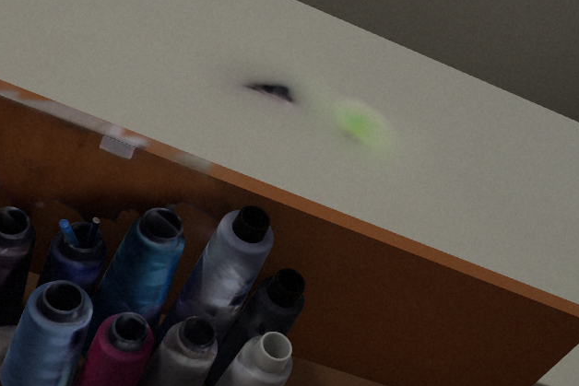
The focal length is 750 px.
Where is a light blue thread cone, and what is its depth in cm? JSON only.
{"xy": [54, 343], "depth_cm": 55.8}
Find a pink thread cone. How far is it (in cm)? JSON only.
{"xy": [112, 367], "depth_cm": 55.7}
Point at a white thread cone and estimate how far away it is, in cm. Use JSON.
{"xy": [258, 369], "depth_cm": 59.7}
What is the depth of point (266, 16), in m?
1.130
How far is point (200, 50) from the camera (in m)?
0.994
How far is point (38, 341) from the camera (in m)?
0.558
